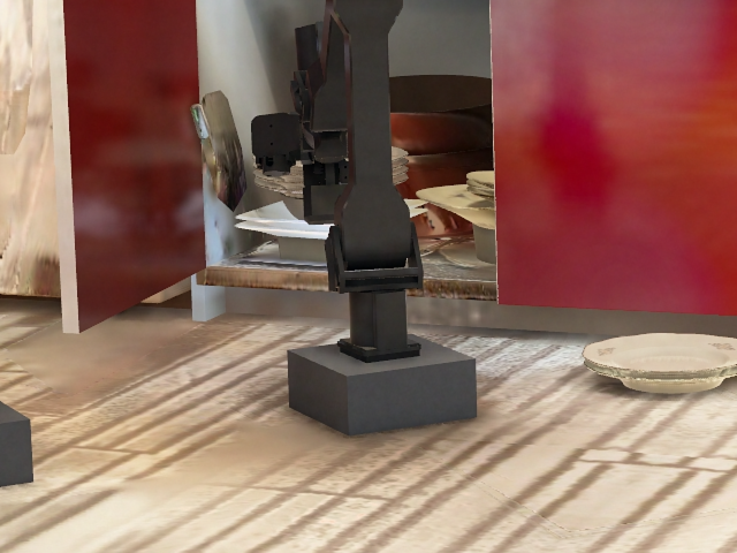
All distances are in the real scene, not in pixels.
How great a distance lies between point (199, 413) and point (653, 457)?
0.491 metres

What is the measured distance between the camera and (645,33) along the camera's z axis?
3.043 metres

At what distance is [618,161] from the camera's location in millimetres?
3080

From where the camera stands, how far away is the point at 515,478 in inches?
102.69

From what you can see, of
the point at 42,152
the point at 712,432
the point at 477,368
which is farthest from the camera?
the point at 42,152

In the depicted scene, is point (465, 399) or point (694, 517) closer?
point (694, 517)

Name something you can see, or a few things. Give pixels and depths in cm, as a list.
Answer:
- cream plate (637, 383): 291.7 cm

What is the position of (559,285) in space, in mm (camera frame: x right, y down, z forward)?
(207, 9, 3131)

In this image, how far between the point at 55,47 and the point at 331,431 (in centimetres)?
49.0

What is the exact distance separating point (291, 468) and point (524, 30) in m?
0.657

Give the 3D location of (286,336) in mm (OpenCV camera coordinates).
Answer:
(-93, 68, 3242)

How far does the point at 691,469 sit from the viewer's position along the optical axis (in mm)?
2622

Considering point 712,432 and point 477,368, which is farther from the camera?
point 477,368

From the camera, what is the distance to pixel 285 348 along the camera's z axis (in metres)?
3.182

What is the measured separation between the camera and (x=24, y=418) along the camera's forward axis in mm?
2628

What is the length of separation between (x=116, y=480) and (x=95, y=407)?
0.299m

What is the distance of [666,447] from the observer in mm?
2703

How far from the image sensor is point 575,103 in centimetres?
308.6
